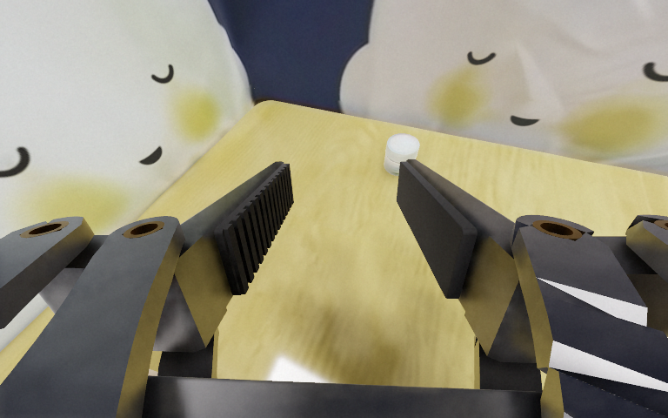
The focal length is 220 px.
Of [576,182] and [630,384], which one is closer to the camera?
[630,384]

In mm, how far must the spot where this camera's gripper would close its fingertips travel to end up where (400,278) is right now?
118

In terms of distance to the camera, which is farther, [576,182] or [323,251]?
[576,182]

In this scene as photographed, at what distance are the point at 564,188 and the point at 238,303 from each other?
33.1 centimetres

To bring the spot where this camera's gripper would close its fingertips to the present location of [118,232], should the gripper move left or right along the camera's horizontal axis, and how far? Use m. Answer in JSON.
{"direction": "left", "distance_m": 0.043}

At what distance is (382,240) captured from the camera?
0.211 meters

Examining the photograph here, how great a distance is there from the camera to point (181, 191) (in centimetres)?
26.4

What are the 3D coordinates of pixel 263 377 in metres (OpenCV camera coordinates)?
(-0.050, 0.119, 0.159)

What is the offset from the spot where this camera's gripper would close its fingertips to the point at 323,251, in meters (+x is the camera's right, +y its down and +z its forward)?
(-0.015, 0.054, 0.096)

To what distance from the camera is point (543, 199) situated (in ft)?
0.729

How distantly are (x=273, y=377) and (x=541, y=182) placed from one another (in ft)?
1.007

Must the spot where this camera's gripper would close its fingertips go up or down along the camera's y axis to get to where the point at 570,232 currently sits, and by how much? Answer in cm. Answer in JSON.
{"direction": "down", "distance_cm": 1.8}

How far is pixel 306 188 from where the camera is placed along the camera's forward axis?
253 millimetres

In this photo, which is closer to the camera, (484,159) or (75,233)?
(75,233)

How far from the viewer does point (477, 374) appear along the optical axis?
44 millimetres

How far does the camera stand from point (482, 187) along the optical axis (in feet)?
0.774

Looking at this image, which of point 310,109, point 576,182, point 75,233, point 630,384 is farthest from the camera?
point 310,109

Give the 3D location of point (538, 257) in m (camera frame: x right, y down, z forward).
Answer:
(0.028, 0.007, 0.030)

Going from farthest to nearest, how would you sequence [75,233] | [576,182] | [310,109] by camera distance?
[310,109] → [576,182] → [75,233]

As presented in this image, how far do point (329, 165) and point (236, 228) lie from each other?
0.222 meters

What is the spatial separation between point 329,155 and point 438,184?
0.722 ft

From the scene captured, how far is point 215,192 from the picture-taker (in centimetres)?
26.0

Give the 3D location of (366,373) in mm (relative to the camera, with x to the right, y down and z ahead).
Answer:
(23, 114, 156)

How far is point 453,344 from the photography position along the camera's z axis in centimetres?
16.2

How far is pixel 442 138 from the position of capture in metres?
0.282

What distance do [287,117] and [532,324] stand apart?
35.3 cm

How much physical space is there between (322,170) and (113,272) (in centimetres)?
24.3
